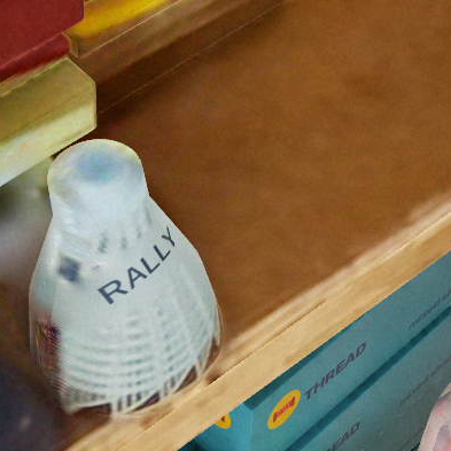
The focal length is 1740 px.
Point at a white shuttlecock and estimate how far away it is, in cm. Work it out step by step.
Pixel: (107, 349)
Opposite edges: (28, 310), (192, 246)
Apparent size = √((192 − 28)² + (310 − 246)²) = 176 px
True size ≈ 4.3 cm
Distance from the camera = focal length × true size / apparent size = 1740 × 4.3 / 176 = 42.5 cm
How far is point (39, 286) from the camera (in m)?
0.419
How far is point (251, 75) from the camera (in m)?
0.503
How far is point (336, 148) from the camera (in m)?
0.487
